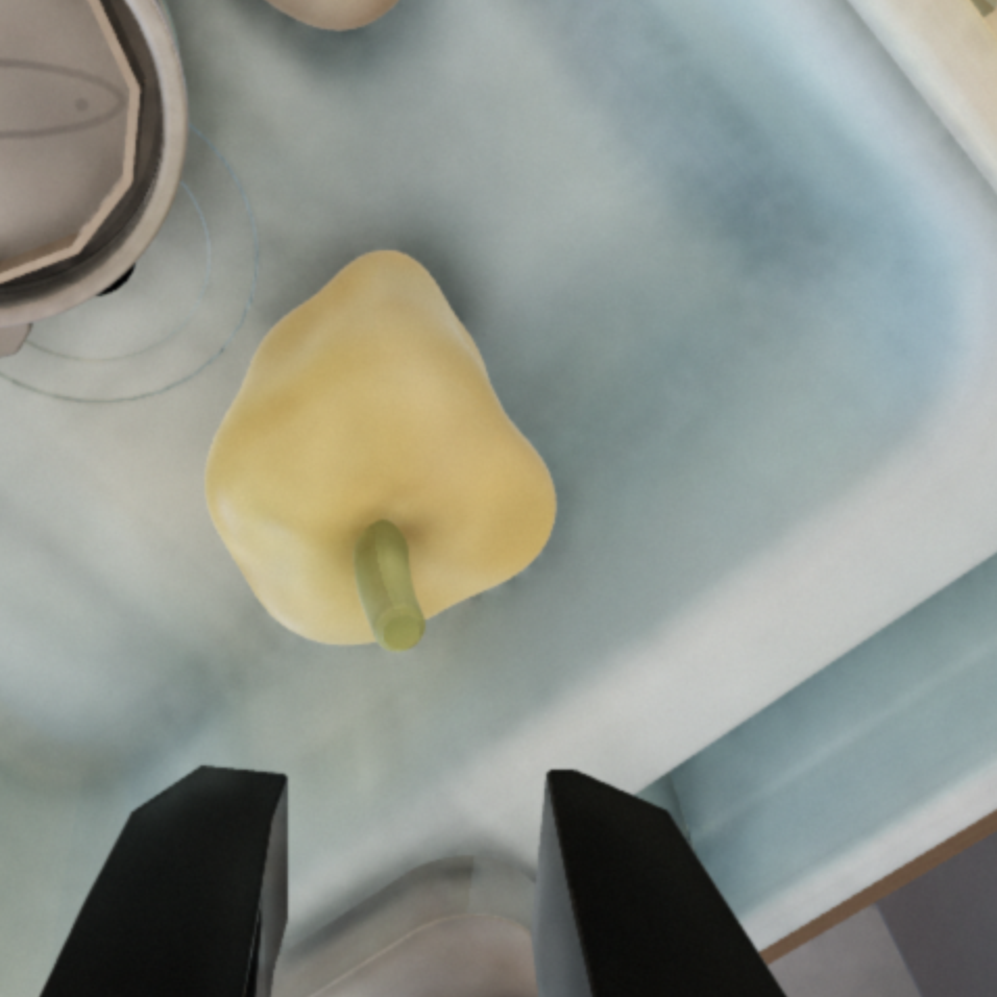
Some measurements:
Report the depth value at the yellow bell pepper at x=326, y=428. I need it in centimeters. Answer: Roughly 15.7 centimeters.
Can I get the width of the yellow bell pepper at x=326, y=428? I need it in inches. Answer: Roughly 1.7 inches.
